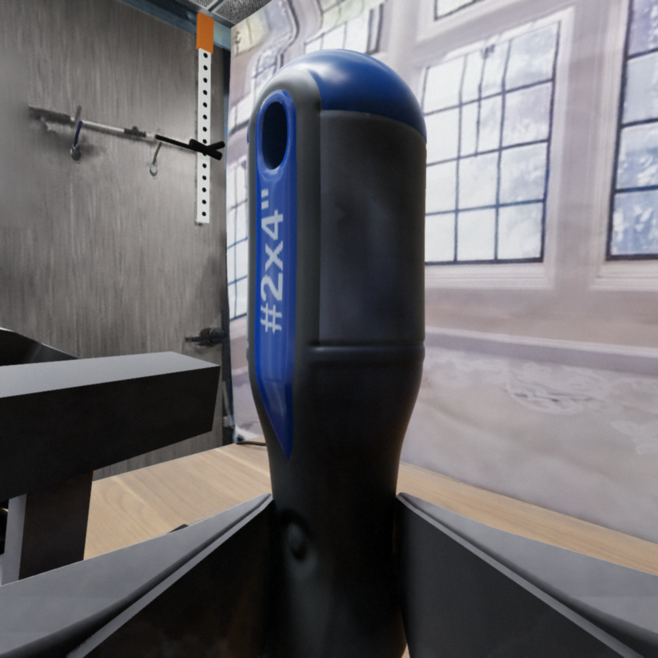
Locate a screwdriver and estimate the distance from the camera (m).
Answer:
[358, 362], 0.067 m

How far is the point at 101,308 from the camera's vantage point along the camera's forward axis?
1753 millimetres

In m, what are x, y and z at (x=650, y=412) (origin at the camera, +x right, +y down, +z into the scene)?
(0.334, 0.086, 0.452)

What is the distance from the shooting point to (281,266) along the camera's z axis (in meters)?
0.069

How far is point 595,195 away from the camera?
468 millimetres

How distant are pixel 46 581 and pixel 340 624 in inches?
2.13

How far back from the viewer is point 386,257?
6.9cm

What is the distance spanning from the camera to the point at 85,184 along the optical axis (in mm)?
1690

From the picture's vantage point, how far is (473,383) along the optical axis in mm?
592

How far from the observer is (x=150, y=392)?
133mm

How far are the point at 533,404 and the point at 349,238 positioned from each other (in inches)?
21.25

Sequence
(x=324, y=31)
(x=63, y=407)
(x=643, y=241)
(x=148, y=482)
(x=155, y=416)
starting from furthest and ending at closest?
(x=324, y=31)
(x=148, y=482)
(x=643, y=241)
(x=155, y=416)
(x=63, y=407)

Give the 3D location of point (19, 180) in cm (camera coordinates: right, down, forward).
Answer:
(-109.1, -52.4, 153.8)

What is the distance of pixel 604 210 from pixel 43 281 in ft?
5.782

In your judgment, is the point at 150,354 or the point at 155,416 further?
the point at 150,354

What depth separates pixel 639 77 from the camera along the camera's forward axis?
1.448 feet

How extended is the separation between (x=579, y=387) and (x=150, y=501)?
0.542 metres
